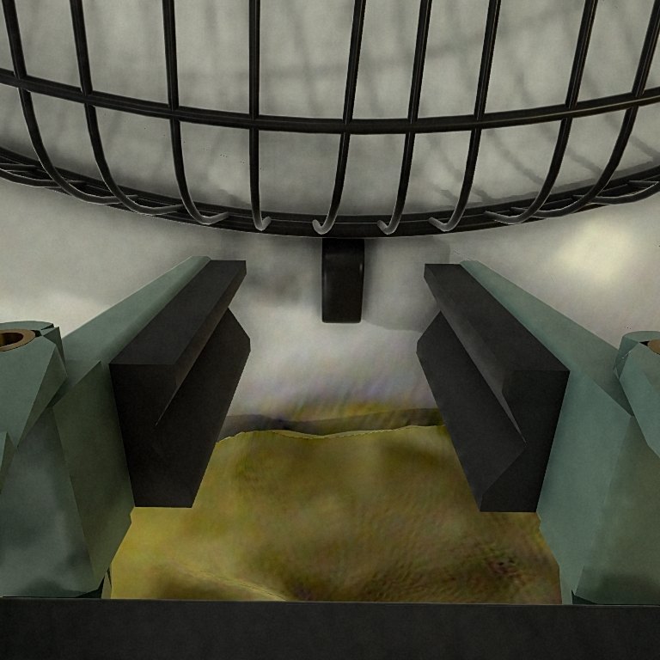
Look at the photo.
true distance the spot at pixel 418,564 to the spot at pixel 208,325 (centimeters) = 9
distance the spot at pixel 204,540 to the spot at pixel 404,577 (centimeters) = 5
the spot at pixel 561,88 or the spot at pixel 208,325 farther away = spot at pixel 561,88
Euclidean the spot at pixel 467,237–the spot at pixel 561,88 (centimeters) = 3
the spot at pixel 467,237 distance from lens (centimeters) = 11
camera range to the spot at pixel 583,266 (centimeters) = 11
